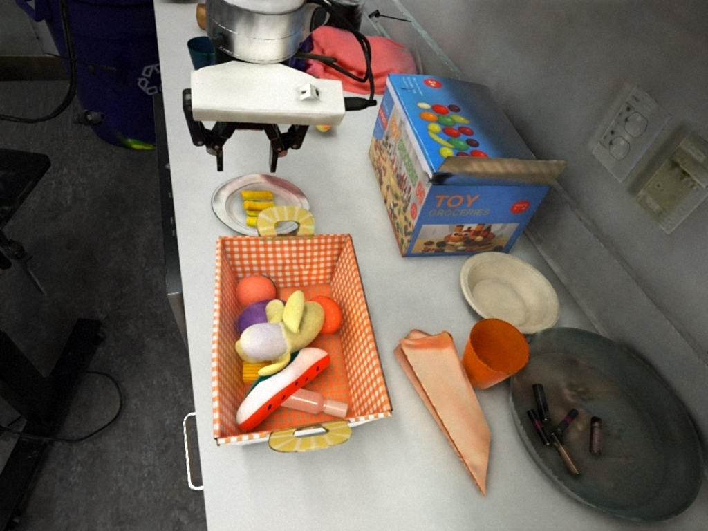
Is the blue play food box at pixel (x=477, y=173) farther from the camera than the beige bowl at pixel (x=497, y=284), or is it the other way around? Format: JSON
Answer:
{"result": "beige bowl"}
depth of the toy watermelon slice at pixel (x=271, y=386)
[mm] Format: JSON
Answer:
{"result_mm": 492}
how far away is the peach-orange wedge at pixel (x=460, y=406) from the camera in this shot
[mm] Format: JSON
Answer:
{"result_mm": 556}
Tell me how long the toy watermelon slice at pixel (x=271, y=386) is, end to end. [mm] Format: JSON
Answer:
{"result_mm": 122}
